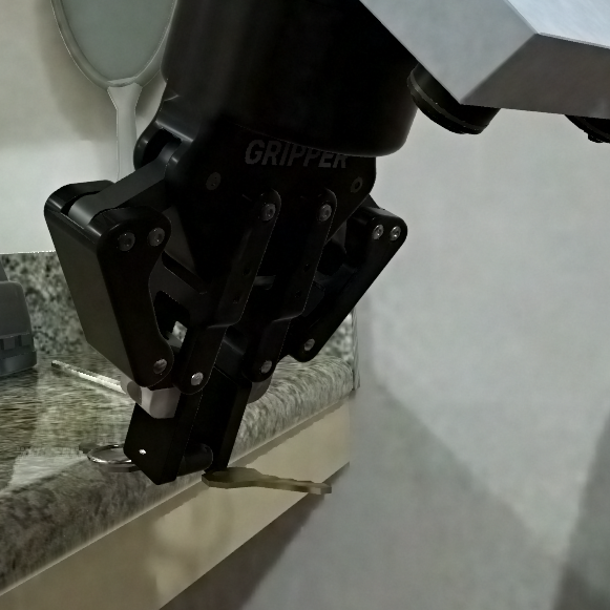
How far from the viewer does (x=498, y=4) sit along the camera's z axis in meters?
0.182

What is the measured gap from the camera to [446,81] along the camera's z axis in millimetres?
191

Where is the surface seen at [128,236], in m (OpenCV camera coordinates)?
(-0.046, -0.018, 0.256)

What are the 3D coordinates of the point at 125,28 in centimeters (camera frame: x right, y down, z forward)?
(-16.2, -24.8, 90.0)

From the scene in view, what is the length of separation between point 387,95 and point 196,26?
53mm

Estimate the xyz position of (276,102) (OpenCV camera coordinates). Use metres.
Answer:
(-0.008, -0.051, 0.258)

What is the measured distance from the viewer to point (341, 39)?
25.3cm

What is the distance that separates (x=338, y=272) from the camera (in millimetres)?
342

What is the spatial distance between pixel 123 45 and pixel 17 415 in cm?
43.4

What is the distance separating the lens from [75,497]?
0.419m

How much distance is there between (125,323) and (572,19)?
13.7 centimetres

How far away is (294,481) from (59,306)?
67.5 centimetres

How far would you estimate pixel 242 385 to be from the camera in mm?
329

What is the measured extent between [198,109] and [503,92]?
0.098 m

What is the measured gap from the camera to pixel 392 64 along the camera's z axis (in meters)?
0.263

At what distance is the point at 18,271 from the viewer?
96.4 cm

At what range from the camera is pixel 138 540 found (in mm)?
504
